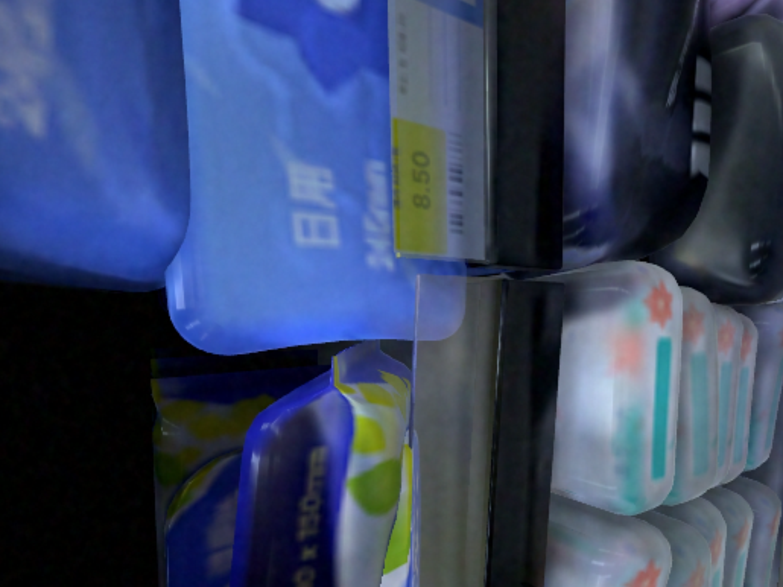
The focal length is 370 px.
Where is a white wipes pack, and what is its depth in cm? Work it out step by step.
Position in the image: (700, 408)
Edges: (688, 501), (705, 296)
Size in the image = √((705 - 688)² + (501 - 296)²) = 206 px
Real size ≈ 10.7 cm
Distance = focal length × real size / size in the image = 370 × 10.7 / 206 = 19.2 cm
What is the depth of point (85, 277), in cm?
10.1
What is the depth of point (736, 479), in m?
0.275
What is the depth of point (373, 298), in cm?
13.1
